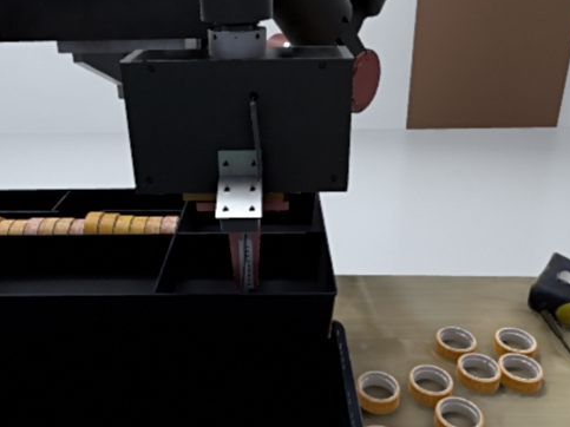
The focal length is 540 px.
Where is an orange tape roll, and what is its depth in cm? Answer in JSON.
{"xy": [431, 372], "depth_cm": 45.3}
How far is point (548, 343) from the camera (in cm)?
49.6
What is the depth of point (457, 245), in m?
1.952
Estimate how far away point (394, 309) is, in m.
0.548
